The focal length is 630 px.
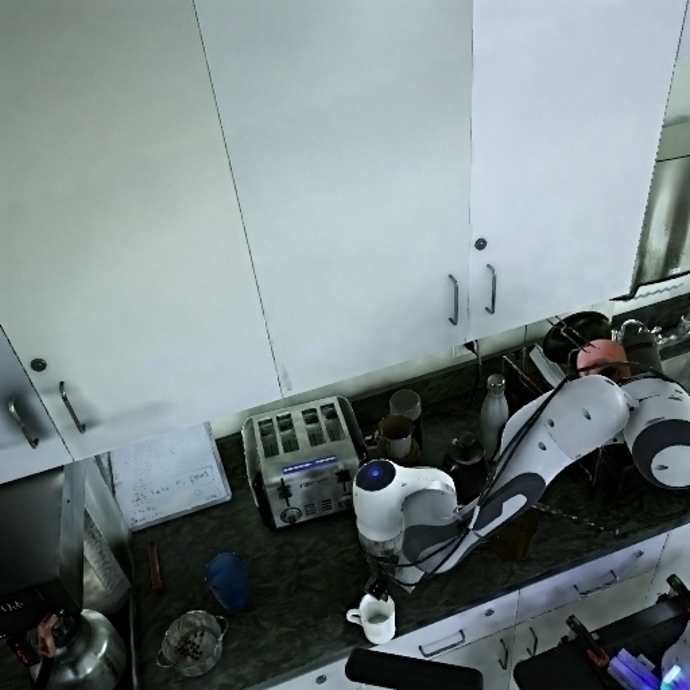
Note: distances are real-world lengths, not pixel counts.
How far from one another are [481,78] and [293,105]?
0.312m

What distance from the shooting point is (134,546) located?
1.550 meters

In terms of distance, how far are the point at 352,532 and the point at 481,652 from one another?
0.433 metres

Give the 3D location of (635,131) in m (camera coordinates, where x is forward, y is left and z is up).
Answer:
(1.154, -0.535, 0.394)

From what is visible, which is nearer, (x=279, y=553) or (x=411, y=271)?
(x=411, y=271)

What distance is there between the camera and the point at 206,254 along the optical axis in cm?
101.6

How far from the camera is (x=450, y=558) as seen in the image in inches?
38.92

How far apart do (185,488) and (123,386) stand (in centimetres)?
56.7

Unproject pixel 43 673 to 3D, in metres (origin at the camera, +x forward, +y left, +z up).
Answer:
(1.145, 0.550, -0.600)

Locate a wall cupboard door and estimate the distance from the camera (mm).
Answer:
(566, 116), 1090 mm

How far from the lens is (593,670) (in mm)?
1310

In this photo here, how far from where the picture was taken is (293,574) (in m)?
1.441

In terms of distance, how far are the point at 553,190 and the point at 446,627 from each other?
0.961 meters

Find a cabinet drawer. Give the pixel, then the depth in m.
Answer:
(577,586), 1.480 m

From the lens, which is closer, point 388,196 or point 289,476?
point 388,196

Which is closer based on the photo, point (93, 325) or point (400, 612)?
point (93, 325)

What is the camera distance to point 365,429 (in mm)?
1786

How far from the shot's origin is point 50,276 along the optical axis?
0.955 metres

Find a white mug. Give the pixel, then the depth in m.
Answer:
(382, 625), 1.242 m

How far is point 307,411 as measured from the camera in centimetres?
161.4

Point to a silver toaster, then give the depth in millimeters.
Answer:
(290, 479), 1450 millimeters
